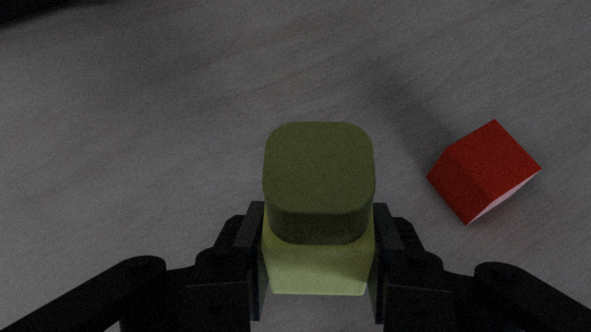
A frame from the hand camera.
The horizontal and vertical correction to target the red cube at pixel (489,150) is 75 millimetres right and 13 millimetres up.
In camera coordinates, the red cube at pixel (489,150) has a depth of 206 millimetres.
